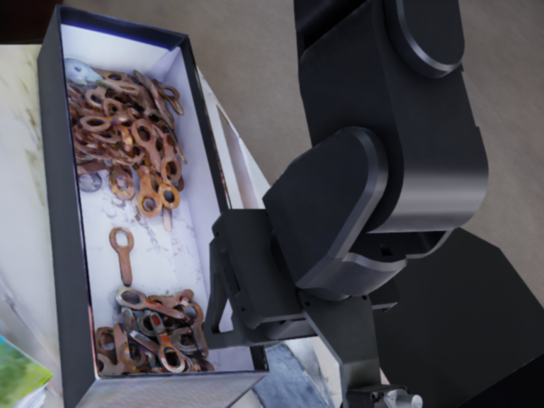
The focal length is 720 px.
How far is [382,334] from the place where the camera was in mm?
926

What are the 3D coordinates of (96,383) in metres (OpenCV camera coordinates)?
(-0.106, 0.109, 0.439)

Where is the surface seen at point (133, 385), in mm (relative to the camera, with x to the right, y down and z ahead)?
(-87, 114, 456)

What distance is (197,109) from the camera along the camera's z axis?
63.9 cm

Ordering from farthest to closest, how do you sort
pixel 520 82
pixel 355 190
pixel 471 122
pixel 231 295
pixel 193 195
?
pixel 520 82, pixel 193 195, pixel 231 295, pixel 471 122, pixel 355 190

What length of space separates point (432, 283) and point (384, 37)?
2.483 feet

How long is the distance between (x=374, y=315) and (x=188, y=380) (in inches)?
19.95

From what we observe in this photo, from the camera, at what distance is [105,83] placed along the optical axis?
641 mm

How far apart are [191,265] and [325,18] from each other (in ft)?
0.945

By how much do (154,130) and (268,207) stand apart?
0.281m

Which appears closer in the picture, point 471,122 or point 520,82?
point 471,122

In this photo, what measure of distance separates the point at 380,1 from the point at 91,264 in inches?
12.74

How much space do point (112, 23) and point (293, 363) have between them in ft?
1.099

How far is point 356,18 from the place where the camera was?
0.334 m

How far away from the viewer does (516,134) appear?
1970 mm

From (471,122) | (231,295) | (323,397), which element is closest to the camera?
(471,122)

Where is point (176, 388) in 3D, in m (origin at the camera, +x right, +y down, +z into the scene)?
(-0.063, 0.122, 0.478)

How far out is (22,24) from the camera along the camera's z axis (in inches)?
49.53

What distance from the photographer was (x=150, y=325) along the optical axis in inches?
21.45

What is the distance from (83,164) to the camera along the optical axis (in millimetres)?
599

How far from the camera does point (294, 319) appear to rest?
0.374 meters

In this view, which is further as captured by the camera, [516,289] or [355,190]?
[516,289]

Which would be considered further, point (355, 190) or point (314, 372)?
point (314, 372)
